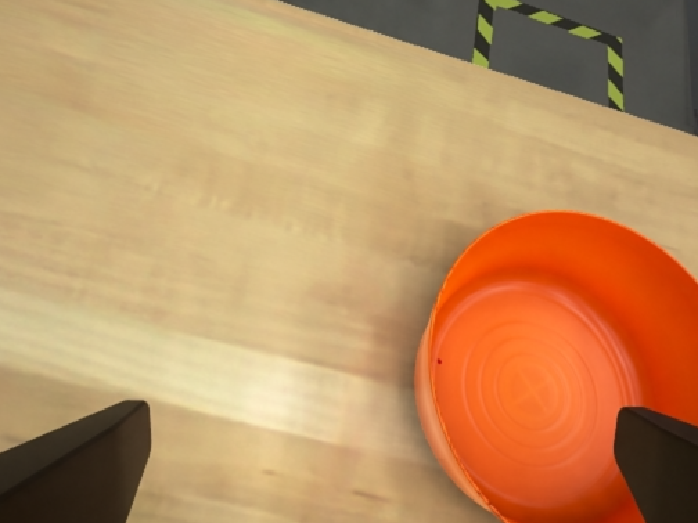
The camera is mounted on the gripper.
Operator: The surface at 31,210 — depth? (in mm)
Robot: 215 millimeters
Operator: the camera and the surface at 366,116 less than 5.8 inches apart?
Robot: no
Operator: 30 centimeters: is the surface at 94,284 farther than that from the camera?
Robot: no
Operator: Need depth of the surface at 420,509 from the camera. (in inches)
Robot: 8.1 inches
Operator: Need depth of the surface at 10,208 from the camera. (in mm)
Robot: 214 millimeters
